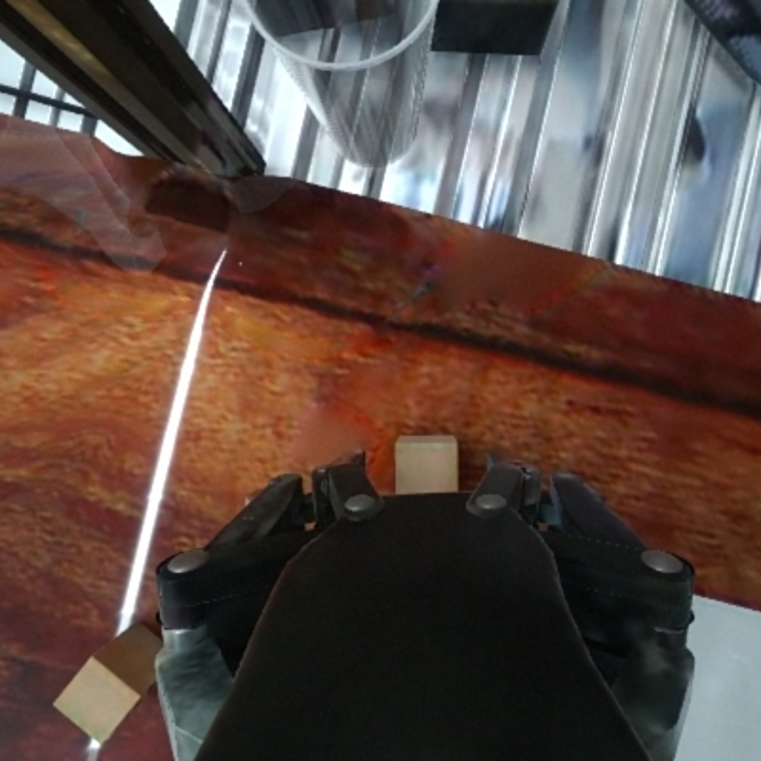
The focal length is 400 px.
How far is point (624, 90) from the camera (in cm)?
22.6
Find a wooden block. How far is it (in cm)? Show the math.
Position in the image: (97, 693)
Endpoints: (90, 658), (142, 701)
Apparent size = √((142 - 90)² + (701 - 658)²) = 67 px
Actual size ≈ 3.2 cm
Depth = focal length × actual size / apparent size = 400 × 3.2 / 67 = 19.1 cm
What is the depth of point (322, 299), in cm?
22.1
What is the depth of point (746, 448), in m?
0.22
